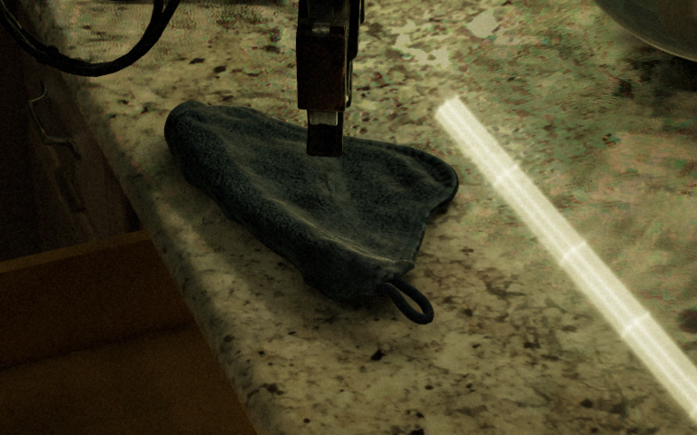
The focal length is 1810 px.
What's the range from the camera to point (352, 222)?
1: 10.7 inches
2: 22.3 inches
3: 46.2 inches

3

how far the dark blue-grey cloth located at (377, 205) from point (491, 427)
1: 18.8 inches
2: 27.6 inches
3: 12.8 inches
4: 8.7 inches

4

How far into the scene is the dark blue-grey cloth located at (377, 205), counting from the camera?
1: 29.9 inches
2: 47.0 inches
3: 19.1 inches

2

From the camera's point of view, which is nearer: point (491, 427) or point (48, 405)?
1: point (491, 427)
2: point (48, 405)

1

Please report the distance between the lens and point (512, 380).
1: 80.3 inches
2: 41.6 inches

2

How far does point (539, 296) lie from the point of view of this shot?
1: 44.2 inches
2: 82.6 inches

1

